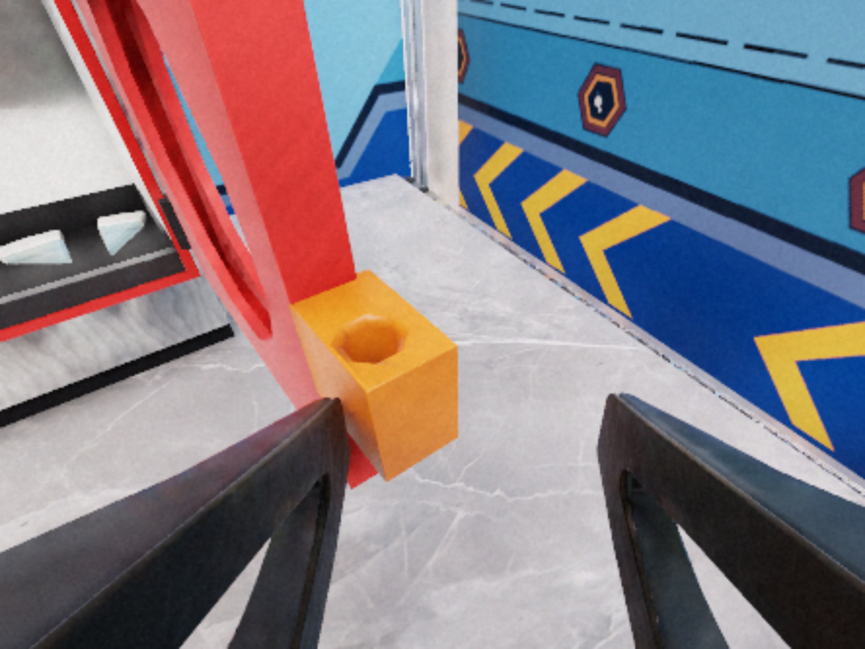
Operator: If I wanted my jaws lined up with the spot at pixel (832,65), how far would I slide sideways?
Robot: 173mm to the right, roughly.
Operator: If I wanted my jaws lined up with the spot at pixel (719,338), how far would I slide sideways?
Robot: 179mm to the right, roughly.
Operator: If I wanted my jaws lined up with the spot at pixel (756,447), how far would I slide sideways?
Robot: 150mm to the right, roughly.
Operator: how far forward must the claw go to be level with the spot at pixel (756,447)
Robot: 114mm or so.
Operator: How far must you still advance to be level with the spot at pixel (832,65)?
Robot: The spot at pixel (832,65): 198mm.
